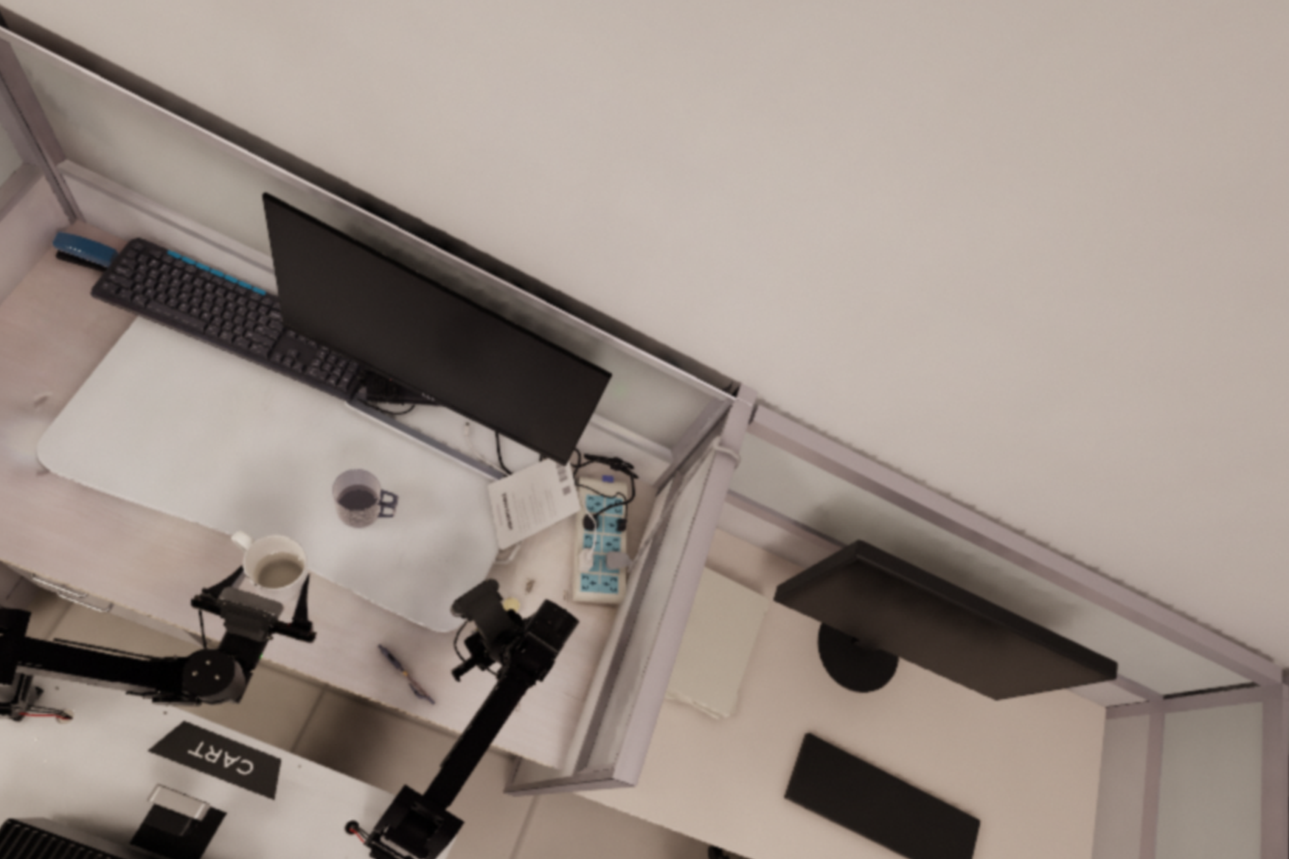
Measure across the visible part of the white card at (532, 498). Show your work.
Actual span ≈ 11.9 cm
Endpoints: (520, 470), (545, 527)
Span in the image = √((545 − 520)² + (527 − 470)²) = 62 px
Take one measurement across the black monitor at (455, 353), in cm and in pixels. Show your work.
Actual span ≈ 54.5 cm
Endpoints: (271, 257), (588, 423)
Span in the image = √((588 − 271)² + (423 − 257)²) = 358 px
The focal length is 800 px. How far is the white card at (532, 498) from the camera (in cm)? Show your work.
Distance = focal length × actual span / span in the image = 800 × 11.9 / 62 = 153.5 cm
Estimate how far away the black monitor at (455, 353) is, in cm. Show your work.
Distance = focal length × actual span / span in the image = 800 × 54.5 / 358 = 121.8 cm
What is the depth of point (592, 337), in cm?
132.8
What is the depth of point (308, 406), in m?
1.461
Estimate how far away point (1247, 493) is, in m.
1.204
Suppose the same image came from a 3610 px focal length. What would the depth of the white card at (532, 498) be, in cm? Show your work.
Distance = focal length × actual span / span in the image = 3610 × 11.9 / 62 = 692.9 cm
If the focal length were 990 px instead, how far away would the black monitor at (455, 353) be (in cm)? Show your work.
Distance = focal length × actual span / span in the image = 990 × 54.5 / 358 = 150.7 cm
